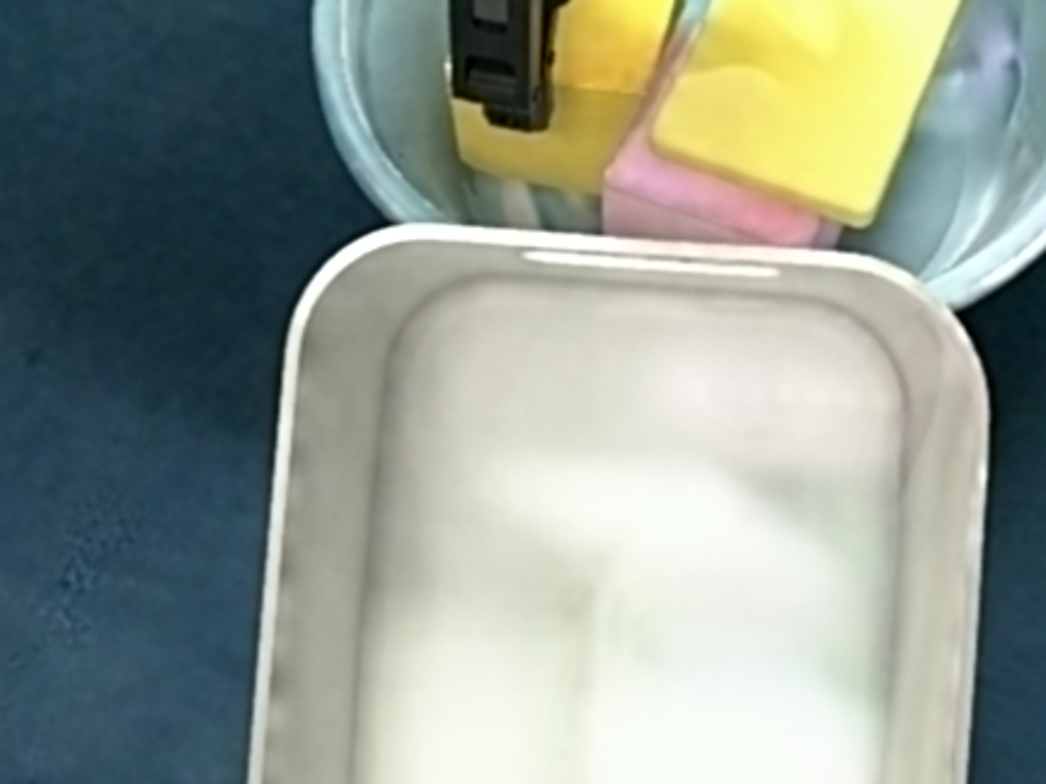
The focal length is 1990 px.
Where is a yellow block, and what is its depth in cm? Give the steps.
Pixel: (855, 30)
Edge pixels: (707, 14), (922, 103)
Apparent span = √((922 − 707)² + (103 − 14)²) = 233 px
Real span ≈ 7.3 cm
Distance from the camera = focal length × real span / apparent span = 1990 × 7.3 / 233 = 62.3 cm
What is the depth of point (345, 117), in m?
0.608
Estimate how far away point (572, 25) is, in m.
0.657
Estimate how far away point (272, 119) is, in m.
0.728
